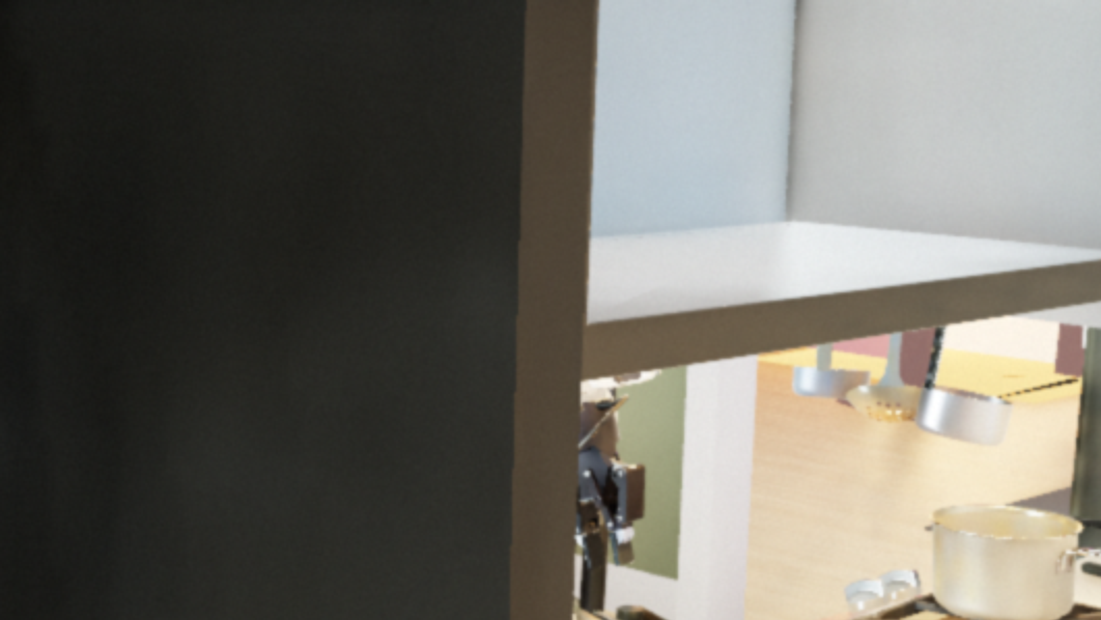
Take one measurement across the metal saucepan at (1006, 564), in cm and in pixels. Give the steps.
Physical size ≈ 15.8 cm
Edge pixels: (933, 564), (1075, 564)
Size in the image = 1075 − 933 = 142 px
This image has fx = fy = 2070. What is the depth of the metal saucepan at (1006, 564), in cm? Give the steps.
Depth = focal length × physical size / size in the image = 2070 × 15.8 / 142 = 230.3 cm
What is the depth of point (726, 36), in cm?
158.9
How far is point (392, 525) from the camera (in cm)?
107.6
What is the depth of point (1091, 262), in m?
1.416
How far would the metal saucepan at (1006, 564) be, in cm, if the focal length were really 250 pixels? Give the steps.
Depth = focal length × physical size / size in the image = 250 × 15.8 / 142 = 27.8 cm
